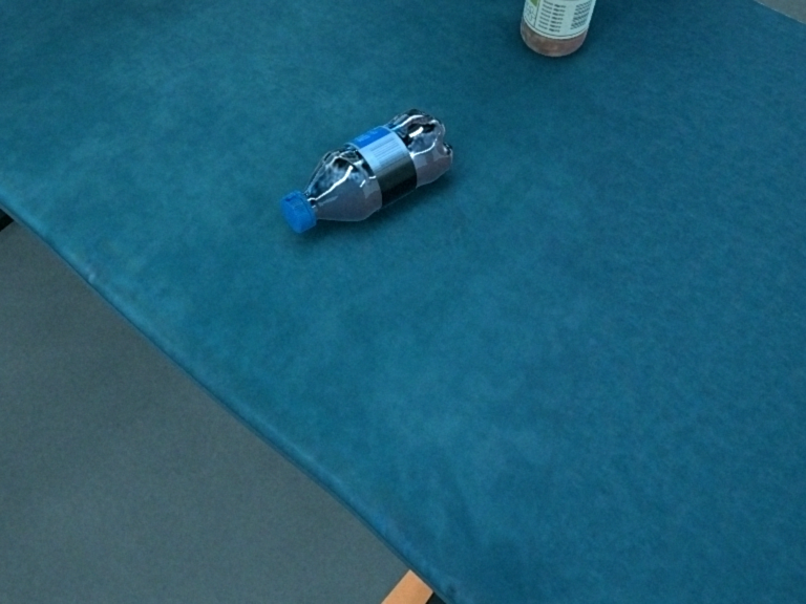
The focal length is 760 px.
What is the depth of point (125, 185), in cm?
64.3
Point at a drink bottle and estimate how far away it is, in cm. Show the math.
Position in the image: (417, 141)
Edge pixels: (310, 204), (445, 132)
Size in pixels = sqrt((445 - 310)**2 + (204 - 132)**2) = 153 px
True size ~ 12.6 cm
Distance = focal length * true size / size in pixels = 760 * 12.6 / 153 = 62.6 cm
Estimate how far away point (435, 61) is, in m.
0.74
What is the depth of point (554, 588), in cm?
49.3
